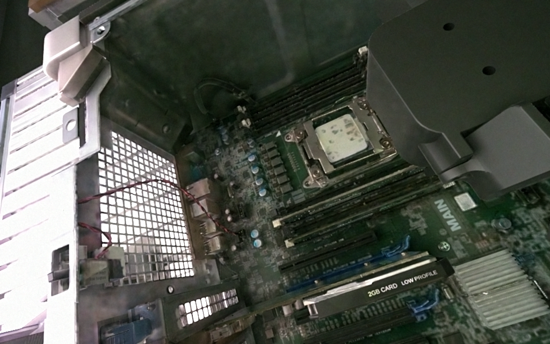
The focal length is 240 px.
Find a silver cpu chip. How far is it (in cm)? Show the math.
Location: (347, 137)
Opposite edges: (334, 119), (350, 158)
Size in the image = √((350 - 334)² + (158 - 119)²) = 42 px
True size ≈ 4.3 cm
Distance = focal length · true size / size in the image = 240 · 4.3 / 42 = 24.6 cm
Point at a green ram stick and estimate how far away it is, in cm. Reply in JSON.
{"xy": [332, 202], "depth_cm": 21.2}
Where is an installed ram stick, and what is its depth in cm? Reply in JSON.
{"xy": [411, 195], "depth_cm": 19.0}
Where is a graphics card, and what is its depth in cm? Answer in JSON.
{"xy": [421, 270], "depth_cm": 13.9}
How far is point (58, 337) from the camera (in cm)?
9.7
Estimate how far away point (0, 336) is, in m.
0.26
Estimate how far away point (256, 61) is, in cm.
24.5
